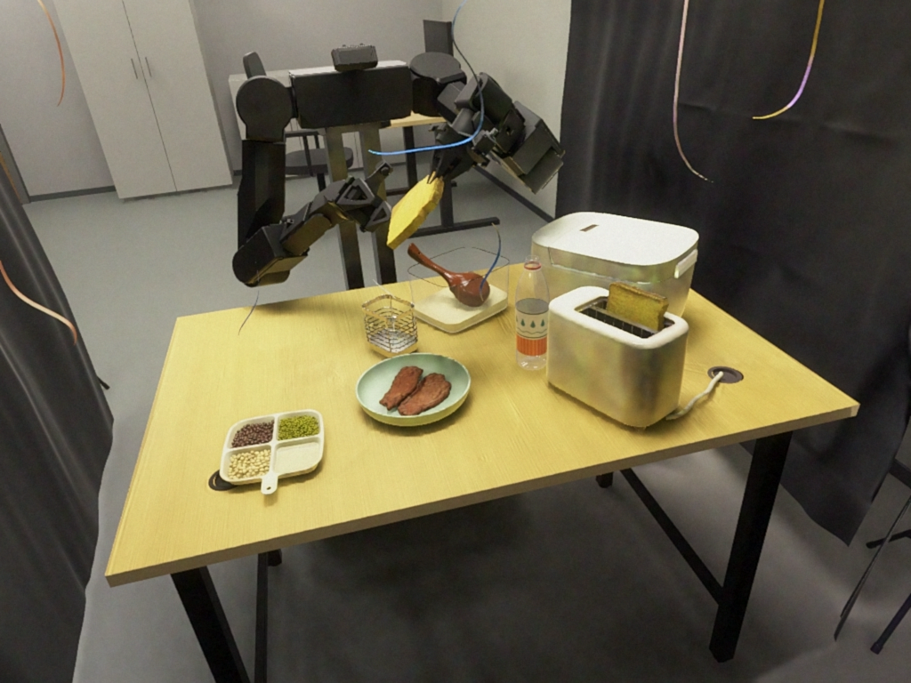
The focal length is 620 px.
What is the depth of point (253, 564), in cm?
176.0
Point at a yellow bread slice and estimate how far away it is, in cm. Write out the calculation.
Position in the image: (403, 224)
Edges: (387, 236), (442, 181)
Apparent size = √((442 − 387)² + (236 − 181)²) = 78 px
Actual size ≈ 13.3 cm
Depth = focal length × actual size / apparent size = 620 × 13.3 / 78 = 105.7 cm
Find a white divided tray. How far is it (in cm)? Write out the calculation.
Position in the image: (276, 445)
Edges: (221, 461), (322, 446)
Apparent size = √((322 − 221)² + (461 − 446)²) = 102 px
Actual size ≈ 15.9 cm
Depth = focal length × actual size / apparent size = 620 × 15.9 / 102 = 96.6 cm
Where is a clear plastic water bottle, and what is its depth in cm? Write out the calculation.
Position in the image: (526, 308)
Edges: (532, 255), (532, 369)
Apparent size = 369 − 255 = 114 px
Actual size ≈ 21.9 cm
Depth = focal length × actual size / apparent size = 620 × 21.9 / 114 = 119.1 cm
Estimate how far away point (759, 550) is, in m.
1.247
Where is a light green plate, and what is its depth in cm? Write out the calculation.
Position in the image: (452, 368)
Edges: (355, 389), (468, 389)
Apparent size = 468 − 355 = 113 px
Actual size ≈ 20.4 cm
Depth = focal length × actual size / apparent size = 620 × 20.4 / 113 = 111.9 cm
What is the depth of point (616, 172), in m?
2.242
